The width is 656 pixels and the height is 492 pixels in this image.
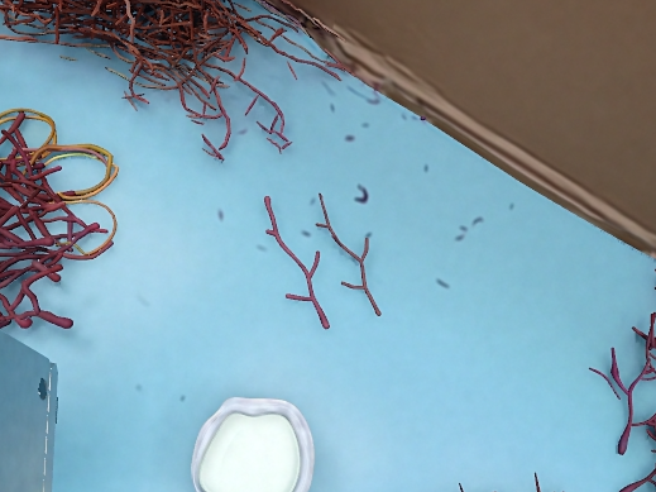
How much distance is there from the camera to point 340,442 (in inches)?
10.43

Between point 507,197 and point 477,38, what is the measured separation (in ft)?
0.360

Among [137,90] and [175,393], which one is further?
[137,90]

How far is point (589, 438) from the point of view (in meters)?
0.284

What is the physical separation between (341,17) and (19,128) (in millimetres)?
225

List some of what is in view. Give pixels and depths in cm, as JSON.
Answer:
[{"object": "cup", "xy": [252, 487], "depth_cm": 22.2}]

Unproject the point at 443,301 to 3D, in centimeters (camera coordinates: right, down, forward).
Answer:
(7.3, 3.5, 30.8)

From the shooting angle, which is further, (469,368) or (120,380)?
(469,368)

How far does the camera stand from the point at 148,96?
34.3 centimetres

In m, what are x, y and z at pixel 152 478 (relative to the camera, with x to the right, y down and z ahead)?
(-0.086, 0.115, 0.246)

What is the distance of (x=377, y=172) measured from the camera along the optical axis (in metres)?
0.343

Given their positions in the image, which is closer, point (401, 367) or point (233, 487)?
point (233, 487)

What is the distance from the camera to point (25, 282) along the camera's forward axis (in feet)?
0.837

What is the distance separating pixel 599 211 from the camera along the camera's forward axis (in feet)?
1.125

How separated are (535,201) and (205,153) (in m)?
0.233

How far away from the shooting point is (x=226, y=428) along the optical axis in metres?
0.232

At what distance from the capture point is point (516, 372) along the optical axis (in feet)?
0.968

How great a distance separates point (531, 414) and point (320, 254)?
15.9 centimetres
